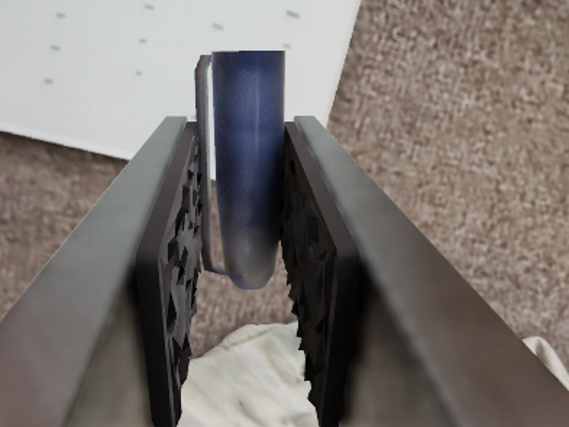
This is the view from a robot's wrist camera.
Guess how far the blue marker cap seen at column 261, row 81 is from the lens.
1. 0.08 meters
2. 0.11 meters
1.

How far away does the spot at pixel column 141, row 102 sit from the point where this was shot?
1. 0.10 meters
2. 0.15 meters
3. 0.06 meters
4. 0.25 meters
2.

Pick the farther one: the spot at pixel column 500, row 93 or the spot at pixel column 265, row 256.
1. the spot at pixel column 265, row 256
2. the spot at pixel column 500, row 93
2.

